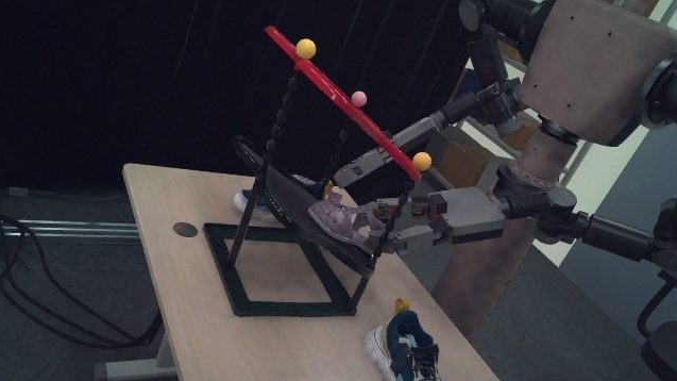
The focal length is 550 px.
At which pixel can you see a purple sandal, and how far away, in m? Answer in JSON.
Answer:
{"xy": [340, 217], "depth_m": 1.000}

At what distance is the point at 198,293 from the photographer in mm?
961

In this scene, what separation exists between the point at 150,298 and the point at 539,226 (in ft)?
4.124

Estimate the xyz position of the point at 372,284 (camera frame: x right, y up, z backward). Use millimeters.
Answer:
(73, -203, -1191)

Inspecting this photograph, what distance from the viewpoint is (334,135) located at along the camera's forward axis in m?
2.711

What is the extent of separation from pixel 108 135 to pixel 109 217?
1.037 feet

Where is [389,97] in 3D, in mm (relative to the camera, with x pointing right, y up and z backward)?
(251, 458, -2721)

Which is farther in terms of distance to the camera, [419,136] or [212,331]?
[419,136]

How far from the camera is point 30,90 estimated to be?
1.859 m

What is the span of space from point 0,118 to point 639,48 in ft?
6.167

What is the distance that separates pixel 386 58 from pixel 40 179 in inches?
61.09

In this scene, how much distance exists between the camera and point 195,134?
234.4 centimetres

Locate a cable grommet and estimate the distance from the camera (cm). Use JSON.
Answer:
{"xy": [180, 230], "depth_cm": 109.8}

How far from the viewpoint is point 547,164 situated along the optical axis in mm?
1265

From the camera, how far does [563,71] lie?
1180mm

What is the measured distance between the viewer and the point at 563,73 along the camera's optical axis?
1.179 meters

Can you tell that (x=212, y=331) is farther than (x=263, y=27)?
No

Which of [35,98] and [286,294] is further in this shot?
[35,98]

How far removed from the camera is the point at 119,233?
1958mm
